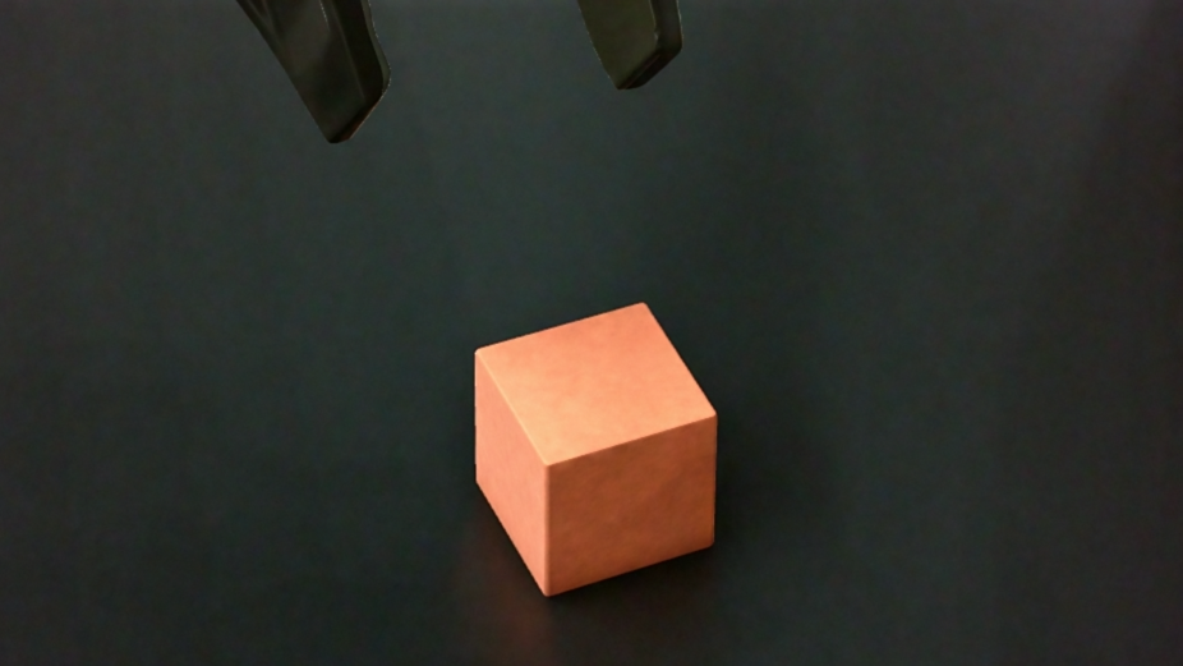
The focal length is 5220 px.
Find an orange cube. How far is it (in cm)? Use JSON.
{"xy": [555, 441], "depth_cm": 96.6}
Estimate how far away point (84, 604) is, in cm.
98.5
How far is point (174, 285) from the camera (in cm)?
105.0
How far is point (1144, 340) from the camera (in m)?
1.04
